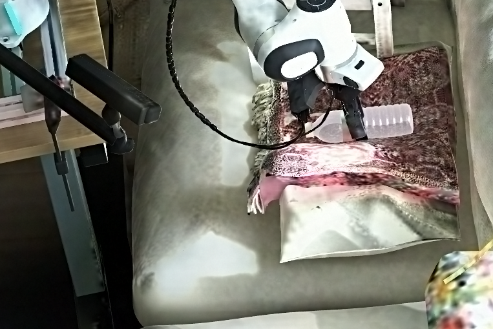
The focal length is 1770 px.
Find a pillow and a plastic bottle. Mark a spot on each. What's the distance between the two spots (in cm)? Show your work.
Pillow: pixel (353, 207), depth ≈ 311.9 cm
Plastic bottle: pixel (377, 121), depth ≈ 329.7 cm
Offset in the image plane ≈ 15.6 cm
Depth offset = 329.7 - 311.9 = 17.8 cm
Distance = √(offset in the image plane² + depth offset²) = √(15.6² + 17.8²) = 23.7 cm
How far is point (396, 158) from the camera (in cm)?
320.6
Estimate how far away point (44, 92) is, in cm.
275.5
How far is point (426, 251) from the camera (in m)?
3.255
